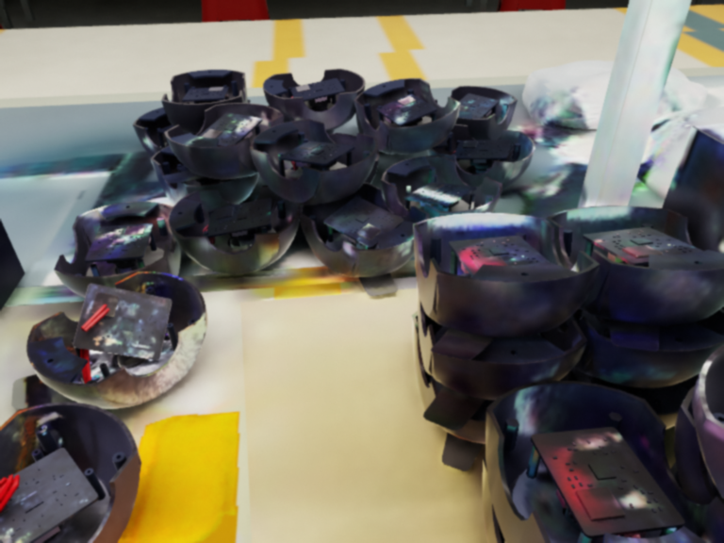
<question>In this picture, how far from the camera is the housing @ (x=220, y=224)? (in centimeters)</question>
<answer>46.0 centimetres.</answer>
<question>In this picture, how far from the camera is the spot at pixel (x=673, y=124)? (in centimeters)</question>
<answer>59.0 centimetres.</answer>
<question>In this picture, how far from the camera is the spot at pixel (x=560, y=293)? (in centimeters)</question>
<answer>25.4 centimetres.</answer>
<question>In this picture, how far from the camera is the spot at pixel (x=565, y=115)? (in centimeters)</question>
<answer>66.2 centimetres.</answer>
